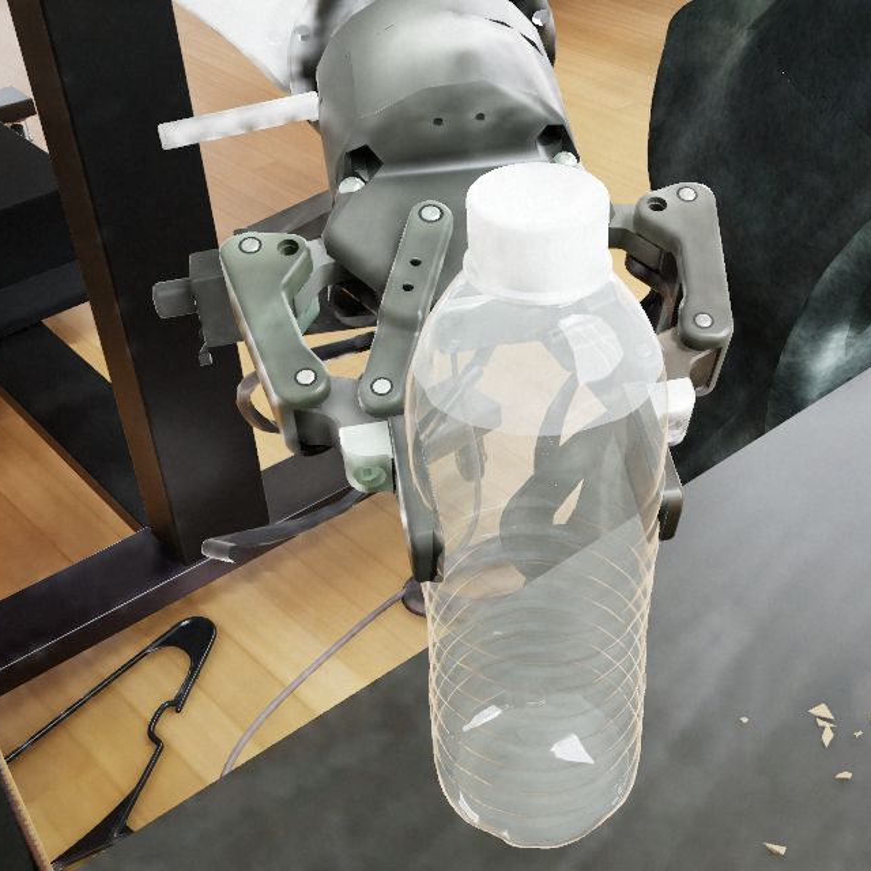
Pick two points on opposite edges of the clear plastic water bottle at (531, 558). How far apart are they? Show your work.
Actual span ≈ 5.3 cm
Edge pixels: (438, 558), (654, 560)
Span in pixels = sqrt((654 - 438)^2 + (560 - 558)^2) = 216 px
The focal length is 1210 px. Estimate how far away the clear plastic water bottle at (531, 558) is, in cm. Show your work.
Distance from the camera = focal length * actual span / span in pixels = 1210 * 5.3 / 216 = 29.7 cm
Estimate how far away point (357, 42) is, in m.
0.353
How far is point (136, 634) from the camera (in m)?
1.105
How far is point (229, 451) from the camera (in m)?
1.015
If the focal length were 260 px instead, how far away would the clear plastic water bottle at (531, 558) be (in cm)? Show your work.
Distance from the camera = focal length * actual span / span in pixels = 260 * 5.3 / 216 = 6.4 cm
